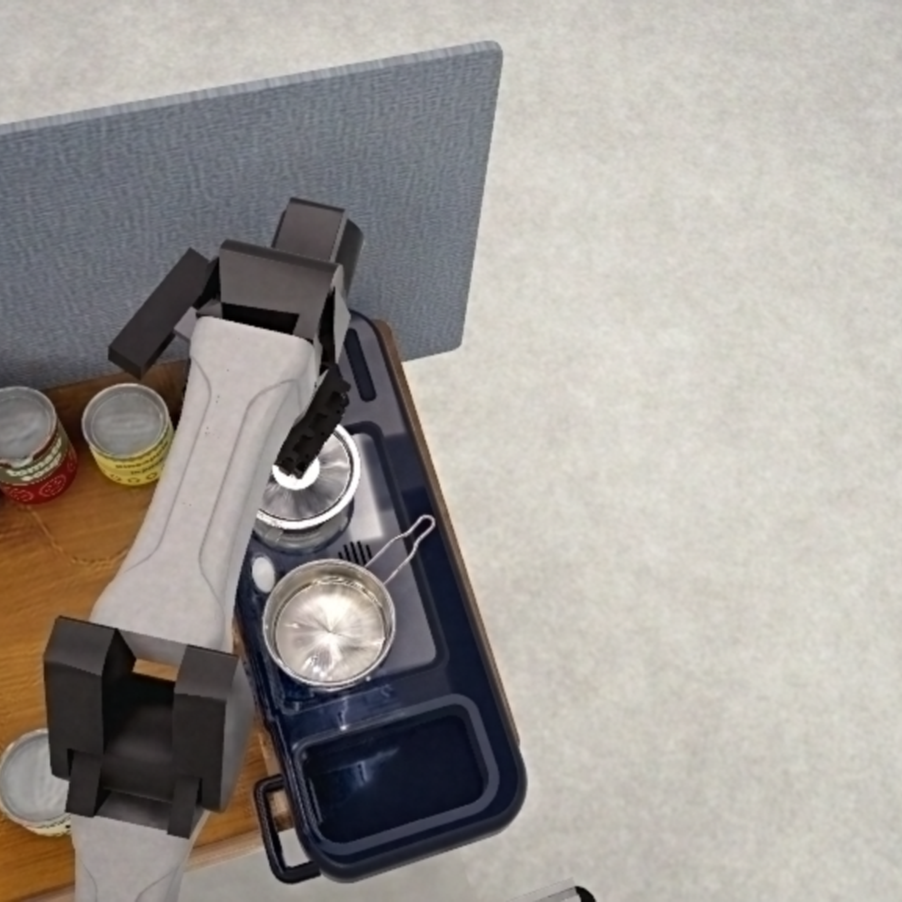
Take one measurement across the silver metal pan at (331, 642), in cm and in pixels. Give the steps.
True size ~ 8.6 cm
Edge pixels: (340, 559), (382, 661)
Size in the image = sqrt((382 - 340)**2 + (661 - 559)**2) = 110 px
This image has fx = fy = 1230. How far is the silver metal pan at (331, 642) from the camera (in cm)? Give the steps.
Depth = focal length * true size / size in the image = 1230 * 8.6 / 110 = 96.2 cm
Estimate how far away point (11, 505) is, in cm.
100.9
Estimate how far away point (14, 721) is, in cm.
93.8
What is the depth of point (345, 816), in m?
0.924
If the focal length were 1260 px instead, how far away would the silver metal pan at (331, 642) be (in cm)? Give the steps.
Depth = focal length * true size / size in the image = 1260 * 8.6 / 110 = 98.5 cm
